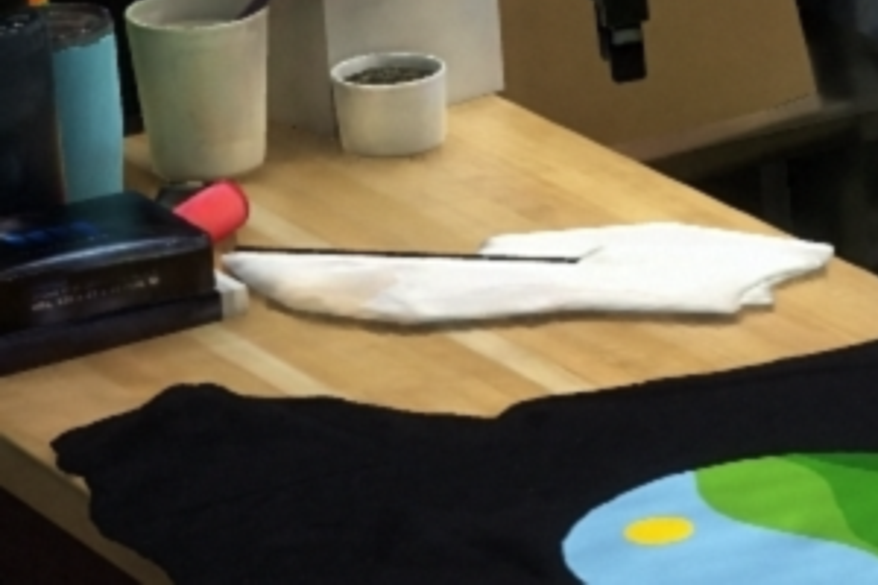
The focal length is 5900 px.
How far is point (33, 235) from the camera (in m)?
3.901
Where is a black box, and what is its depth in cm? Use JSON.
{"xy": [136, 235], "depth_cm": 389.0}
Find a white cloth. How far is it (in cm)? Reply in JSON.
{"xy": [703, 285], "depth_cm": 389.3}
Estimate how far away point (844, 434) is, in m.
3.619
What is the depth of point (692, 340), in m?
3.812
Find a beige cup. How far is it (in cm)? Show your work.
Pixel: (197, 118)
Opposite edges: (138, 86), (266, 86)
Size in the image = 266 − 138 = 128 px
Physical size ≈ 9.0 cm
Distance = focal length × physical size / size in the image = 5900 × 9.0 / 128 = 414.8 cm
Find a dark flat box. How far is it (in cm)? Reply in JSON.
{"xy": [168, 320], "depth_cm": 387.0}
